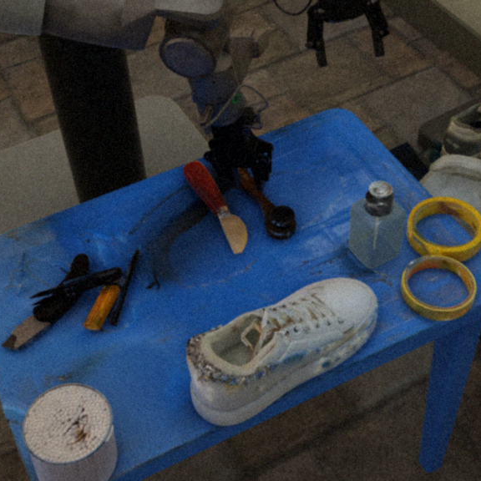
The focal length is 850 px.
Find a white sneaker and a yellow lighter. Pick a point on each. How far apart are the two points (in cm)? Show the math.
White sneaker: at (301, 339), depth ≈ 96.5 cm
Yellow lighter: at (101, 310), depth ≈ 108.3 cm
Difference in the image plane ≈ 24.5 cm
Depth difference = 108.3 - 96.5 = 11.8 cm
Total distance = sqrt(difference in the image plane^2 + depth difference^2) = sqrt(24.5^2 + 11.8^2) = 27.2 cm
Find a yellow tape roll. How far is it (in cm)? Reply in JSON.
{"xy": [463, 253], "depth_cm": 111.3}
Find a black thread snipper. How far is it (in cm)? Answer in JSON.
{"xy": [69, 287], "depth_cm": 107.8}
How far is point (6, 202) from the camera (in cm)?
162.8
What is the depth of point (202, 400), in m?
0.964
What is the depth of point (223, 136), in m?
1.079
